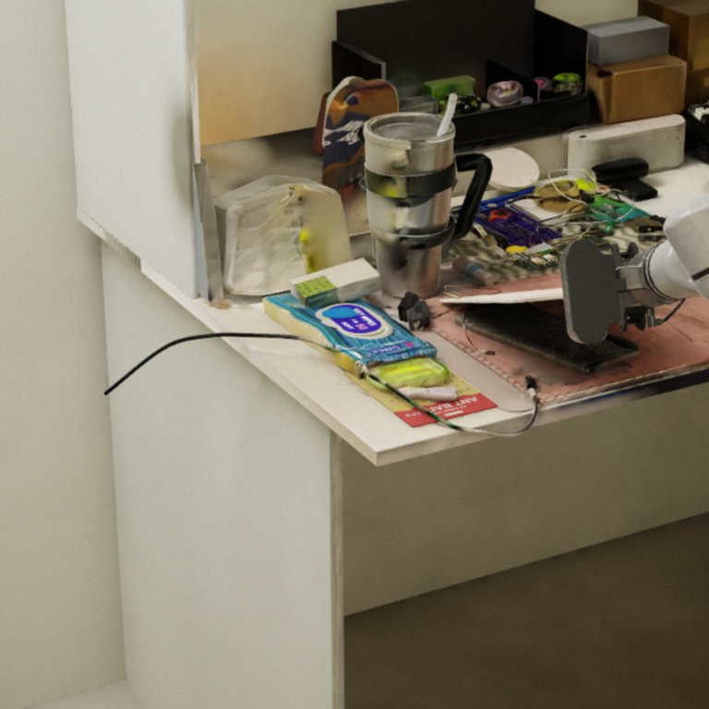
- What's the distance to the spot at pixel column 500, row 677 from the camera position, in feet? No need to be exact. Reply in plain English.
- From where the picture was taken, the spot at pixel column 500, row 677 is about 10 ft away.
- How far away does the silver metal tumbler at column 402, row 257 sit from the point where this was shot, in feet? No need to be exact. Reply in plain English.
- The z-distance from the camera to the silver metal tumbler at column 402, row 257 is 8 ft.
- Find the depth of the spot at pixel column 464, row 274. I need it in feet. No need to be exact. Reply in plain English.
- The scene depth at the spot at pixel column 464, row 274 is 9 ft.
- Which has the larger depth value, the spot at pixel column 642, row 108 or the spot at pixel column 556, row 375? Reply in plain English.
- Comparing the spot at pixel column 642, row 108 with the spot at pixel column 556, row 375, the object at greater depth is the spot at pixel column 642, row 108.
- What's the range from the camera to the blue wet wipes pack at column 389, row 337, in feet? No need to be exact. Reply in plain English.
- Measured from the camera, the blue wet wipes pack at column 389, row 337 is 8 ft away.
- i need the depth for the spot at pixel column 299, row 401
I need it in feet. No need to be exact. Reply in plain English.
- The z-distance from the camera to the spot at pixel column 299, row 401 is 8 ft.
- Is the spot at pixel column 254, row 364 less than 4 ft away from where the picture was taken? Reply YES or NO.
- NO
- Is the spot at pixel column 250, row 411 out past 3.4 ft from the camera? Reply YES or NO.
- YES
